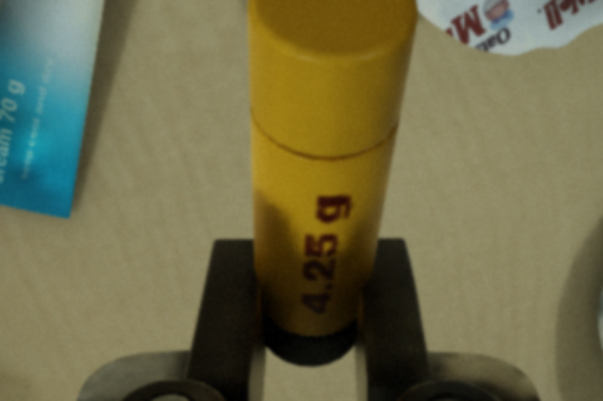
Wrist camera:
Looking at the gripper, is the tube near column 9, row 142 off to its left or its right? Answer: Left for the tube near column 9, row 142.
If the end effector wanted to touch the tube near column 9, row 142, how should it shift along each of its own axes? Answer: It's 11.6 cm left, 4.5 cm down and 19.5 cm forward.
